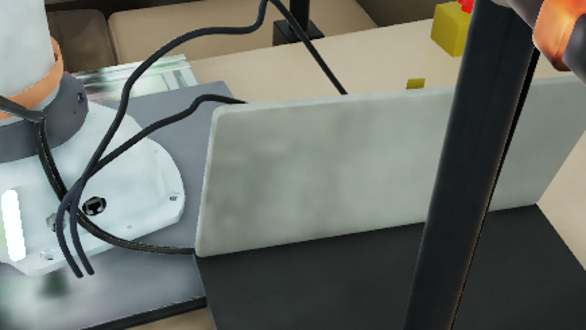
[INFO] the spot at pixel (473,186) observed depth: 36.9 cm
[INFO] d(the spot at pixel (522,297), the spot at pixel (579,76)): 40.7 cm
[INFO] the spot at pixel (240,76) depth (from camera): 94.8 cm
